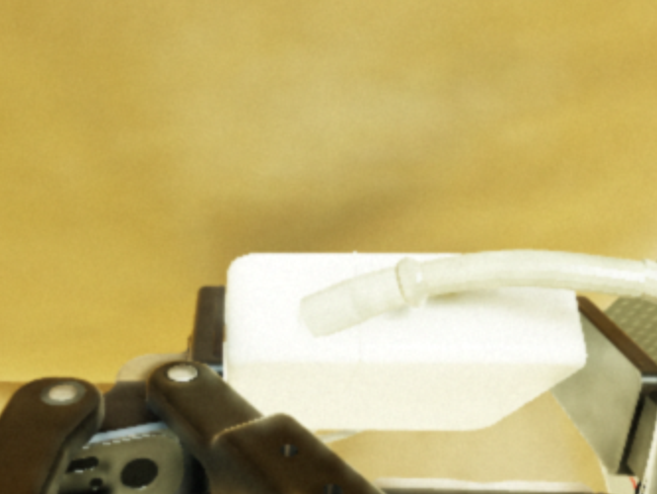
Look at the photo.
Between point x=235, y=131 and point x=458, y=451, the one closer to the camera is point x=235, y=131.
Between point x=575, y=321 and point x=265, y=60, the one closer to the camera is point x=265, y=60.
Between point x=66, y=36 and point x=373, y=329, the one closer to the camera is point x=66, y=36.
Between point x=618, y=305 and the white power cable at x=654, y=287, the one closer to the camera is the white power cable at x=654, y=287.
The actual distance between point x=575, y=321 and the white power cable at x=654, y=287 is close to 24mm.
